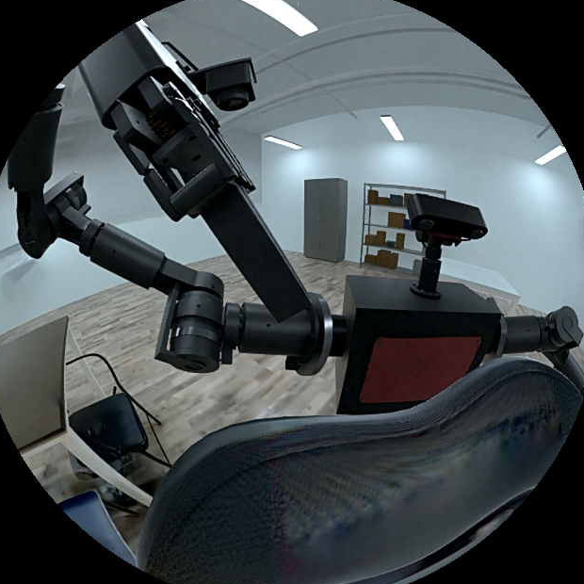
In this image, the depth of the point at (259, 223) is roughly ten centimetres.
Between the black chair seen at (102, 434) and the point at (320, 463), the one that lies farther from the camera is the black chair seen at (102, 434).
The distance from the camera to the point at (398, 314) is thirty-one centimetres.
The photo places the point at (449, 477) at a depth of six centimetres.
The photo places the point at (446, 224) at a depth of twenty-six centimetres.
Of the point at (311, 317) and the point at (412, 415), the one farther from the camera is the point at (311, 317).
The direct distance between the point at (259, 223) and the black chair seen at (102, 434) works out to one hundred sixteen centimetres.
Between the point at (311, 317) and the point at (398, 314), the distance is fifteen centimetres.
